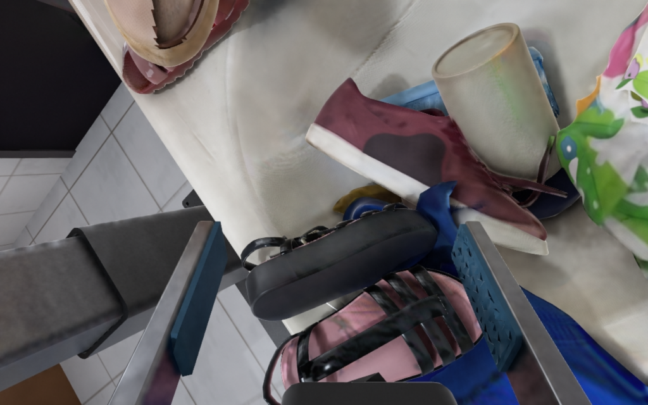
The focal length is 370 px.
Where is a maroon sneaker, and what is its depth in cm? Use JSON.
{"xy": [382, 139], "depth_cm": 35.3}
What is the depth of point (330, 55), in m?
0.45
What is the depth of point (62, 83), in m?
1.45
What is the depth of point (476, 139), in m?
0.33
